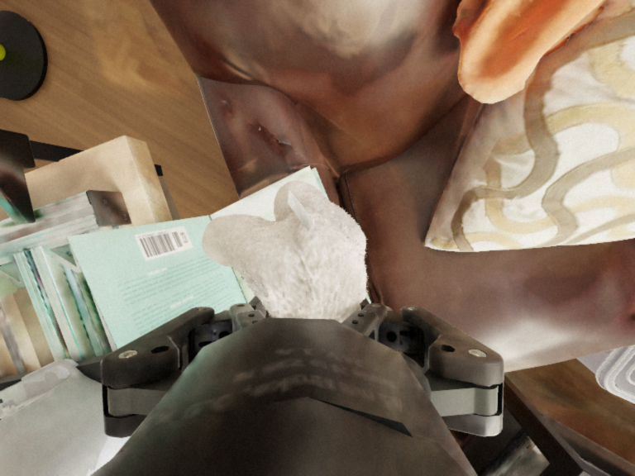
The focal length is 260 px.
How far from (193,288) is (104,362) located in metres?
0.220

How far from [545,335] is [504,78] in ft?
1.567

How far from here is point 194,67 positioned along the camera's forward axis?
13.10 inches

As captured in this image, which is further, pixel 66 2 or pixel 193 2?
pixel 66 2

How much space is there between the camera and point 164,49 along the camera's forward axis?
3.312 feet

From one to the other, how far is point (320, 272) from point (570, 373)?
1362 millimetres

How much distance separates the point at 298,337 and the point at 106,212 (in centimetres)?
31.2

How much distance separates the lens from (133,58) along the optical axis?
1029 mm

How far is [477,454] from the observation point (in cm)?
86.4

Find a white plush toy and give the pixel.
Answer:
(286, 259)

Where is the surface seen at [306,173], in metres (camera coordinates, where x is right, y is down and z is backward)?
(-0.013, -0.077, -0.308)

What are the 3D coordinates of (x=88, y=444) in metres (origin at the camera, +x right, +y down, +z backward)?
(-0.203, 0.184, -0.231)

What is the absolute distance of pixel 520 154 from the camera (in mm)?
313

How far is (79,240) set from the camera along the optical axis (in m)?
0.218

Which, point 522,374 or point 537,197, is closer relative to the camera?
point 537,197

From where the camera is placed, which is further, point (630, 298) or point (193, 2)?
point (630, 298)

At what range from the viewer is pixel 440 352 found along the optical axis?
3.64 inches

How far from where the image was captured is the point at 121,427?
87 millimetres
